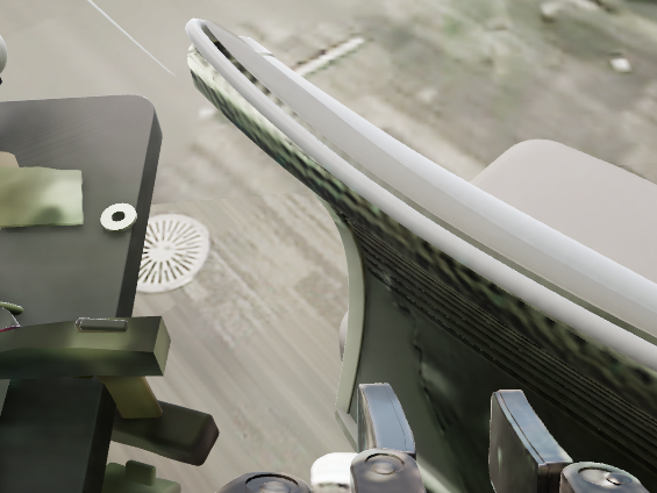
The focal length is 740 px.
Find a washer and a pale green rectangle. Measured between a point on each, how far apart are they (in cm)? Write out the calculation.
Washer: at (112, 226), depth ≈ 39.9 cm
Pale green rectangle: at (26, 194), depth ≈ 41.8 cm
Difference in the image plane ≈ 5.7 cm
Depth difference = 41.8 − 39.9 = 1.9 cm
Straight-line distance = √(difference in the image plane² + depth difference²) = √(5.7² + 1.9²) = 6.0 cm
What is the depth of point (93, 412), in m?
0.33
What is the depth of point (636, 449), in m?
0.56
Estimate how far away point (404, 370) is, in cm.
74.7
